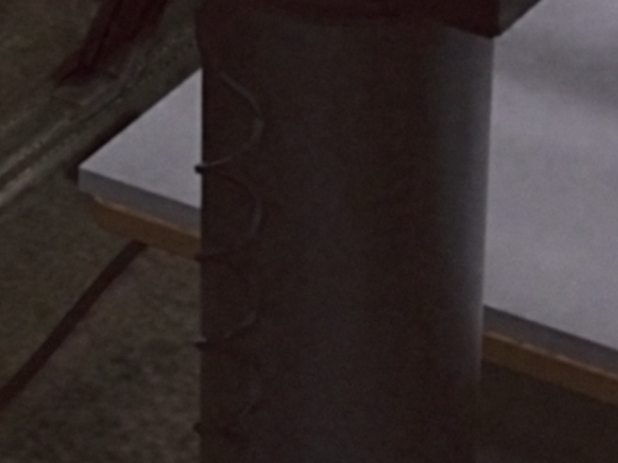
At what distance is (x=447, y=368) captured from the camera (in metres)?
2.641

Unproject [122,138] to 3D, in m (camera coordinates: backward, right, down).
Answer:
(-3.080, -0.119, -0.059)

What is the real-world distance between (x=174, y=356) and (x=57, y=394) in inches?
4.24

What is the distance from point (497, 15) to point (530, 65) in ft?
2.451

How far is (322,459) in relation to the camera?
264.3 centimetres

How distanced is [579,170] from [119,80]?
46.41 inches

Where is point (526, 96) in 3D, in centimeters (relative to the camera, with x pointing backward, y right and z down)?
(-313.2, 14.1, -8.8)

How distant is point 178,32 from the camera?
4281 mm

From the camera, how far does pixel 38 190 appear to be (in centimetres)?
409.9

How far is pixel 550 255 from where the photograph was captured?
297.2 cm

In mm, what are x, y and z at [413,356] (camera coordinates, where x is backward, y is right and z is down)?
(-2618, 56, 68)

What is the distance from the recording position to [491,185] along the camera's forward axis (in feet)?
9.969

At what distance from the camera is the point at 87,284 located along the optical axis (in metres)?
4.001

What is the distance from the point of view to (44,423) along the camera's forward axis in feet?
12.567

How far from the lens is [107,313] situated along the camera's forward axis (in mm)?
3965
